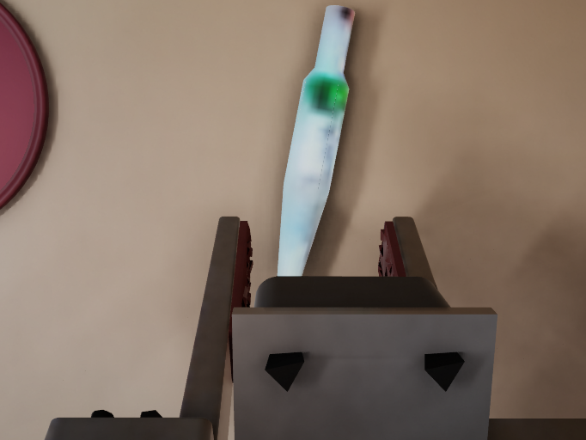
<question>Camera-to-white pen at (298, 183) range? [cm] Roughly is fine. Digits only.</question>
<answer>20</answer>
<question>Is point (312, 319) in excess of 10 cm from the lens? Reply YES or NO.</question>
<answer>NO</answer>
<question>Tell me the distance between the camera and point (537, 421). [cm] Roughly is fine. Digits only.</question>
<answer>9</answer>
<question>Can you tell how far point (249, 236) is from the camera? [cm] Roughly is fine. Digits only.</question>
<answer>15</answer>
<question>Estimate depth: point (344, 86). [cm] Roughly is fine. Digits only.</question>
<answer>20</answer>
